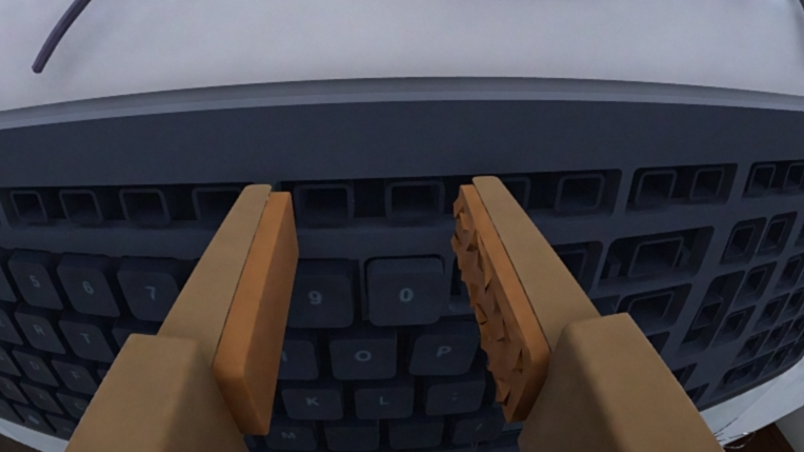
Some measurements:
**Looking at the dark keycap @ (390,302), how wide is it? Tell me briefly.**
0.016 meters

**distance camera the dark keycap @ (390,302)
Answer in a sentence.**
It's about 0.089 meters away.

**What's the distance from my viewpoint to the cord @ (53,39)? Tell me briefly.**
0.079 meters or so.

